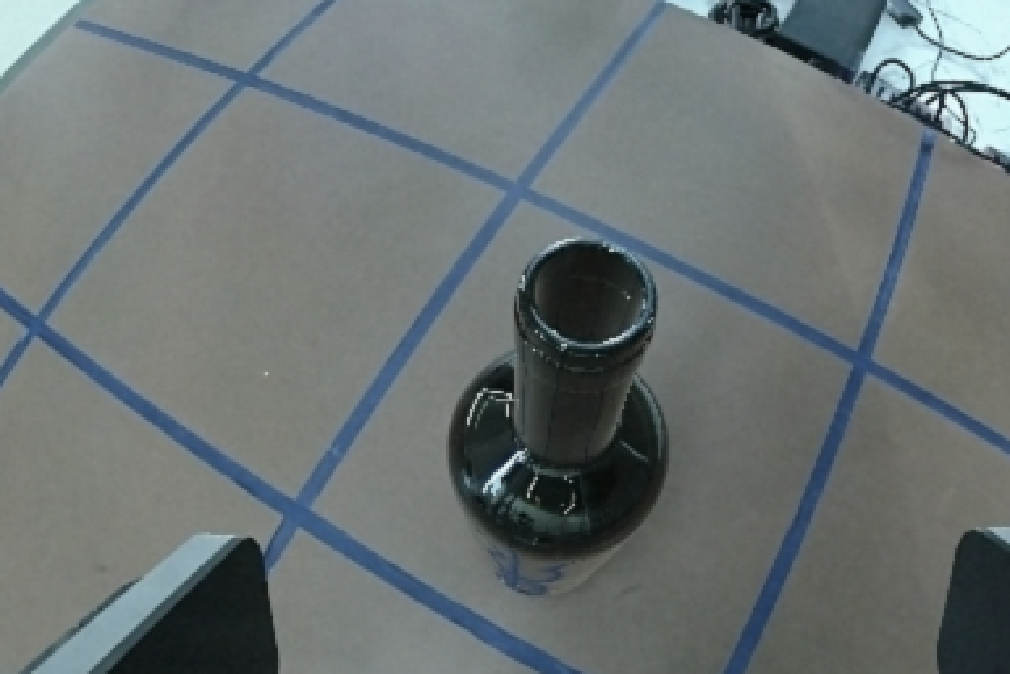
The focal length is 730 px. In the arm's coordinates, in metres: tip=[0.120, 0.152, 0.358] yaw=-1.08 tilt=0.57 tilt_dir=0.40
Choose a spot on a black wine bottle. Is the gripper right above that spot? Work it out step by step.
Black wine bottle: pixel (591, 431)
Going straight down, the gripper lands at: (540, 653)
Gap right in the image ~ 0.006 m
Gap up in the image ~ 0.047 m
Image right, in the arm's axes = (cos(yaw), sin(yaw)) = (cos(-1.08), sin(-1.08)) = (0.471, -0.882)
Image up, in the arm's axes = (-sin(yaw), cos(yaw)) = (0.882, 0.471)
Move = gap right * image right + gap up * image up = 0.006 * (0.471, -0.882) + 0.047 * (0.882, 0.471) = (0.044, 0.017) m
New position = tip + move = (0.120, 0.152) + (0.044, 0.017) = (0.164, 0.169) m
Length of the move = sqrt(0.044**2 + 0.017**2) = 0.047 m
Lined up (within 0.02 m)? 0.047 >= 0.02, so no
